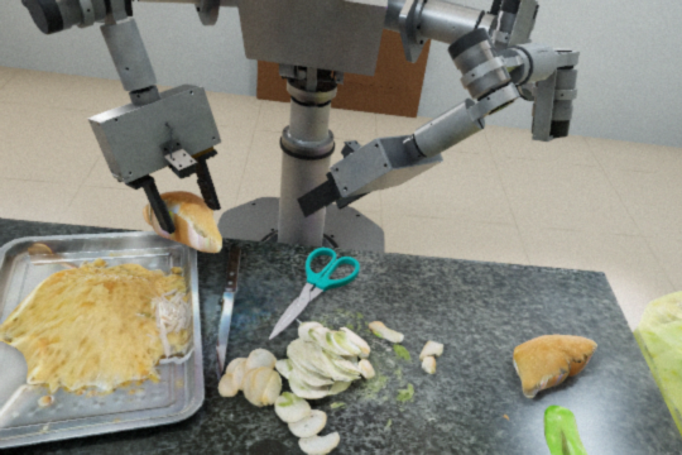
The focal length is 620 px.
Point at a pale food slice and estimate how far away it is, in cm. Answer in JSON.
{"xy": [318, 379], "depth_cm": 86.1}
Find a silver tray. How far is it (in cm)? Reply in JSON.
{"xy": [169, 406], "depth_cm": 81.3}
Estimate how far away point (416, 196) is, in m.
2.793
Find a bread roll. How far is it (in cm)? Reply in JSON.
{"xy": [563, 359], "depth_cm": 92.2}
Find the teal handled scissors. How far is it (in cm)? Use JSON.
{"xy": [297, 305], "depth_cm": 98.9}
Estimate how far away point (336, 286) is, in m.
1.038
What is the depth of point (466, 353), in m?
0.974
